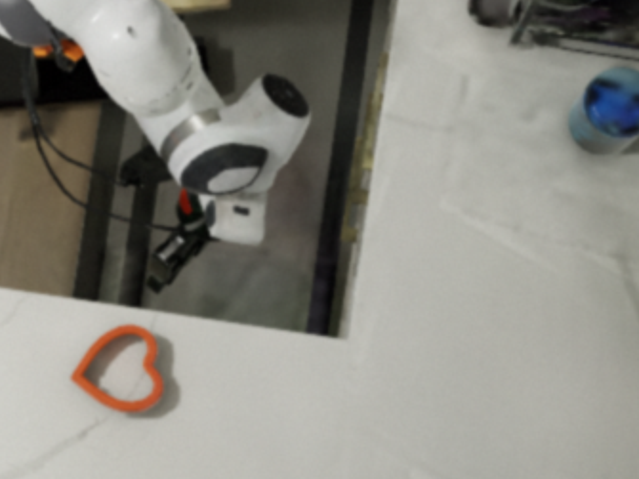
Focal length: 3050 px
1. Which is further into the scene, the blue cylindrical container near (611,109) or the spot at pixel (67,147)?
The spot at pixel (67,147)
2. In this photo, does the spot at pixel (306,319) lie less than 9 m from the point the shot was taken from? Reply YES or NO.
YES
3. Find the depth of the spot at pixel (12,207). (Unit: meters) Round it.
Roughly 4.5 m
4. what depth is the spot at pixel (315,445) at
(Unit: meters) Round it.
Roughly 3.5 m
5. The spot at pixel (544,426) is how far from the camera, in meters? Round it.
Roughly 3.5 m
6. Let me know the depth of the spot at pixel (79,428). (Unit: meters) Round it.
Roughly 3.5 m
